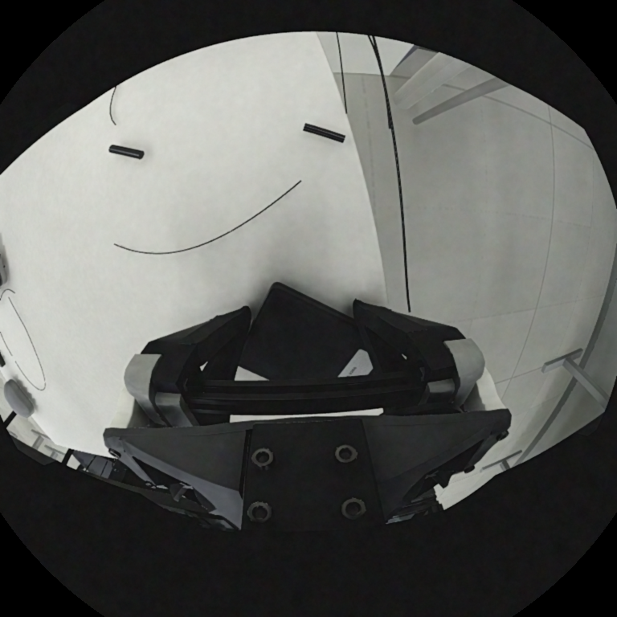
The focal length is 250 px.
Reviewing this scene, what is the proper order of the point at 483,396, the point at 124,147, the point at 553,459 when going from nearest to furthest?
the point at 553,459 → the point at 483,396 → the point at 124,147

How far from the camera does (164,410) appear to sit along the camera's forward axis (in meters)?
0.080

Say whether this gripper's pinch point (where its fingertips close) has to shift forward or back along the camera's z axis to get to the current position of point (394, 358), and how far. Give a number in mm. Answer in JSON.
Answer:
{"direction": "back", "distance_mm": 33}

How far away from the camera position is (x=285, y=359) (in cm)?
16.8

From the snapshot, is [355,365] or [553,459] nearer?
[553,459]

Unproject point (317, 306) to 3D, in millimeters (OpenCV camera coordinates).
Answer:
(6, -1, 155)

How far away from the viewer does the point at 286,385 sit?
8.7 centimetres

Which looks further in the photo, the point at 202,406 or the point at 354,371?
the point at 354,371

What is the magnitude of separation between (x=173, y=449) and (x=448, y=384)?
0.092 metres

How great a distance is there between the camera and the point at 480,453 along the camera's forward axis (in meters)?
0.074

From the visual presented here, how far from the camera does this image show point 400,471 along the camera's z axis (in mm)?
47

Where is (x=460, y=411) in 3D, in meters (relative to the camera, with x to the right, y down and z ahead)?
(0.057, 0.038, 0.078)

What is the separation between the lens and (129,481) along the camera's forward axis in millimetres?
387

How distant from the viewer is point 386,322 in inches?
4.47

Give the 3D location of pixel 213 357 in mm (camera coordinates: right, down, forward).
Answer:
(-54, 28, 135)

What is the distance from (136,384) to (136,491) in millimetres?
498

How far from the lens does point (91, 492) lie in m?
0.009

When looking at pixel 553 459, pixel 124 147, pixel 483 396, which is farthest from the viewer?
pixel 124 147

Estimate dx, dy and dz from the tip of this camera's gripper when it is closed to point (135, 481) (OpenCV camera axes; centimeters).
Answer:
(-39.1, 39.5, 22.7)

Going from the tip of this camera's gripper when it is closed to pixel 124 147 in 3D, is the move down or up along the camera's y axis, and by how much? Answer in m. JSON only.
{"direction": "up", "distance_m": 0.101}

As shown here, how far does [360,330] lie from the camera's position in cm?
15.5

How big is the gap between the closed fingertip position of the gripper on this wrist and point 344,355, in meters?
0.043

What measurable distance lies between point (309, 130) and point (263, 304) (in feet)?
0.342

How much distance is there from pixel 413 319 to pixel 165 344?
110mm

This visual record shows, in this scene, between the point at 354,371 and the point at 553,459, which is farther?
the point at 354,371

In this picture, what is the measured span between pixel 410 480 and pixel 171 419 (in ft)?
0.282

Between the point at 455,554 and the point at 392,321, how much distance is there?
0.100m
